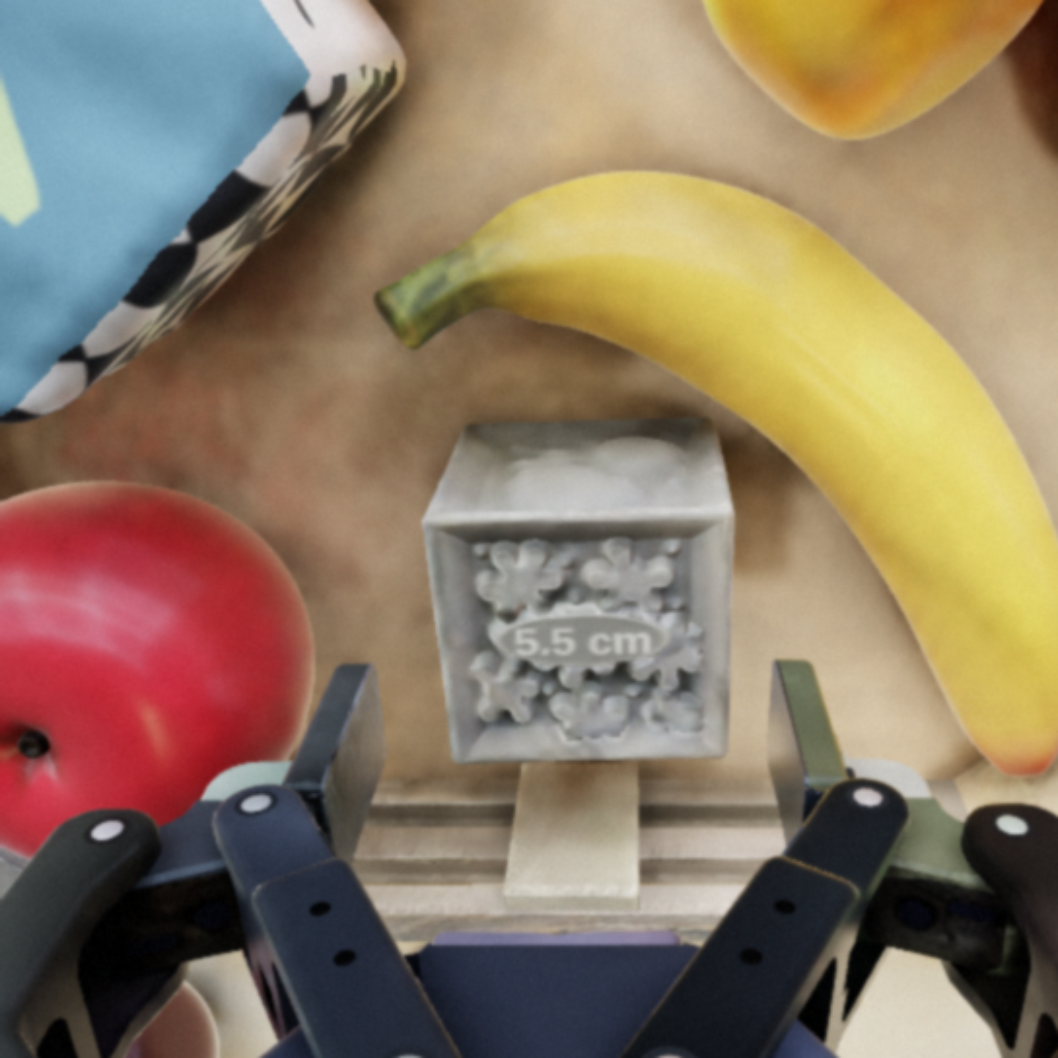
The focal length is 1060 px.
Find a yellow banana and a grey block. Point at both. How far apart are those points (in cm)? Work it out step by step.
Yellow banana: at (969, 588), depth ≈ 21.3 cm
Grey block: at (609, 633), depth ≈ 19.8 cm
Offset across the image ≈ 7.3 cm
Depth offset = 21.3 - 19.8 = 1.5 cm
Straight-line distance = √(offset across the image² + depth offset²) = √(7.3² + 1.5²) = 7.5 cm
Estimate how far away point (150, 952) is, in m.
0.146
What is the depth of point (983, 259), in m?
0.217
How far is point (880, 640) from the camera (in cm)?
25.9
